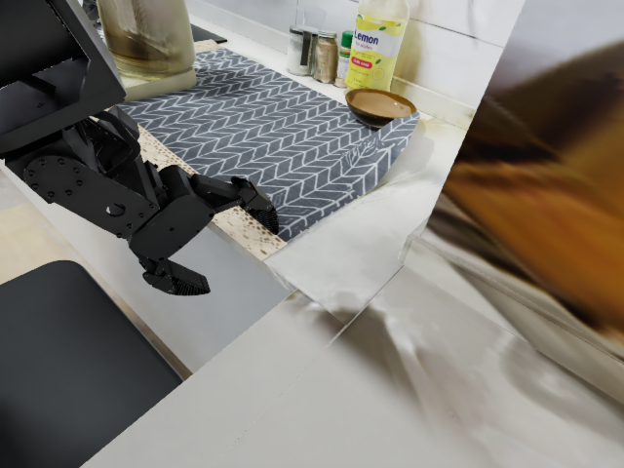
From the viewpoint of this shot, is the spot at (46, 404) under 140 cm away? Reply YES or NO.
YES
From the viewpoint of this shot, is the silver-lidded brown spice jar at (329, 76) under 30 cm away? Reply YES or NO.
NO
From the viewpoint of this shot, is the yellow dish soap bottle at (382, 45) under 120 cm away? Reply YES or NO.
YES
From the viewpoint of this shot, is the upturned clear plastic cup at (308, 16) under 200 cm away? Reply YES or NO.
YES
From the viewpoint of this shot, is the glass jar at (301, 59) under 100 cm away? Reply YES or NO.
YES
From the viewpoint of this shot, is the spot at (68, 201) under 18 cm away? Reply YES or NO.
NO
